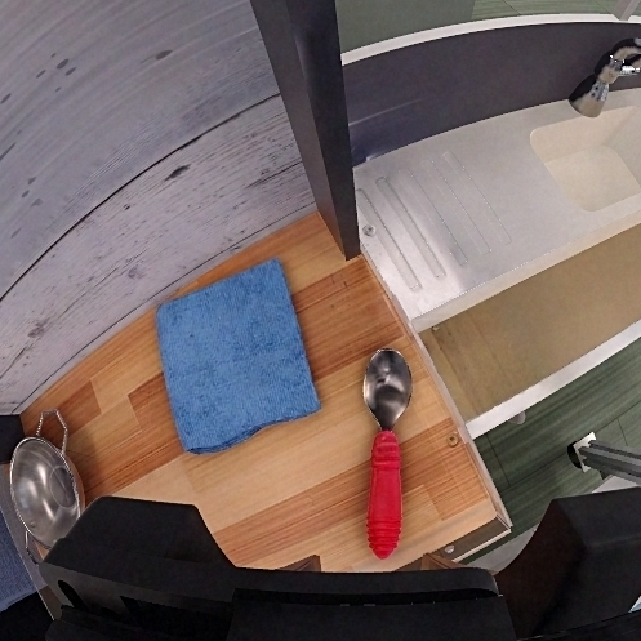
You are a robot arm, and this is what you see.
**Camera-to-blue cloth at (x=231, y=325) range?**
256 mm

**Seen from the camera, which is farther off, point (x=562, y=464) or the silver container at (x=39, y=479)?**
point (x=562, y=464)

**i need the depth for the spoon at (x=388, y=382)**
237 mm

